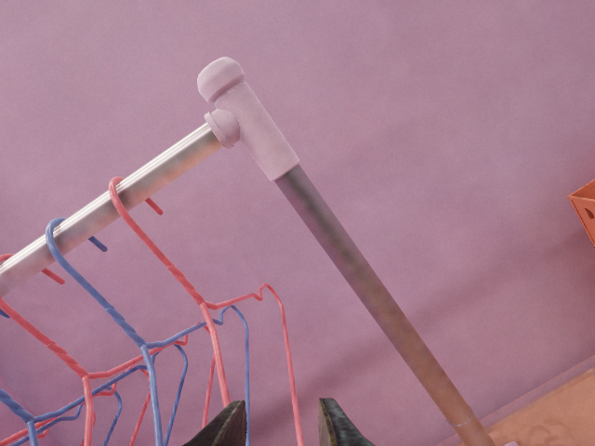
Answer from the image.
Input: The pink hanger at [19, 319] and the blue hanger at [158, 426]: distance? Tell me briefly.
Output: Around 0.113 metres, point to point.
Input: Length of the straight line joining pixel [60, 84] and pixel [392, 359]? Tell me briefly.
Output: Around 0.609 metres, point to point.
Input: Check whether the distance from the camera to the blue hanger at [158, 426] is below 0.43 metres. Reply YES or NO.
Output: YES
